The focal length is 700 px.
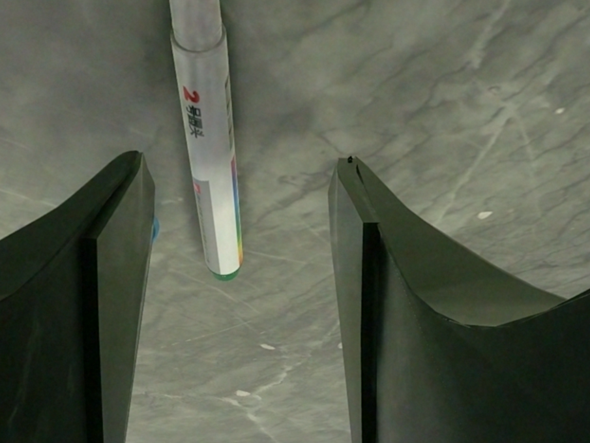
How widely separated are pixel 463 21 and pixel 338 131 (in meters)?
0.04

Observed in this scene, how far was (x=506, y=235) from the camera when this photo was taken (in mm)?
215

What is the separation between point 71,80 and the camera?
0.14 m

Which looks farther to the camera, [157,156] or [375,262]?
[157,156]

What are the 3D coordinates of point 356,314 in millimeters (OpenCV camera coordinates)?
(10, 15, 116)

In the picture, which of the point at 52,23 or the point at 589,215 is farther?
the point at 589,215

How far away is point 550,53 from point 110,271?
0.10m

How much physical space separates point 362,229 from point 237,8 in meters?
0.05

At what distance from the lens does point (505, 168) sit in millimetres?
181

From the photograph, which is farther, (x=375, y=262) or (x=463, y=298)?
(x=375, y=262)

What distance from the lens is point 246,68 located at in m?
0.14

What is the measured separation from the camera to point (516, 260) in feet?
0.76

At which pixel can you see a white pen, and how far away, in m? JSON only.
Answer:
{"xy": [208, 171], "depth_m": 0.157}

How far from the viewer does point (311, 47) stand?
13.9 cm

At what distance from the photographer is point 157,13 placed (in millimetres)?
129

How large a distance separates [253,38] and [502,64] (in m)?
0.05

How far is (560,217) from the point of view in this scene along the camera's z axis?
0.674 feet

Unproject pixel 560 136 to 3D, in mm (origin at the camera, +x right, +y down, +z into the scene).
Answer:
(63, -20, 169)
